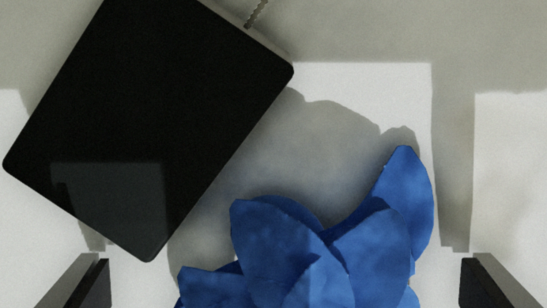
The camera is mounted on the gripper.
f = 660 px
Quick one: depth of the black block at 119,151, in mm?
135 millimetres
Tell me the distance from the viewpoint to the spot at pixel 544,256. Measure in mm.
169 millimetres
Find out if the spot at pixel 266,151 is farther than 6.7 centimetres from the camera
yep
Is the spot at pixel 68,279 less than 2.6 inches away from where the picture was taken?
nope
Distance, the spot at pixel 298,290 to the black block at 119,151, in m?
0.046 metres
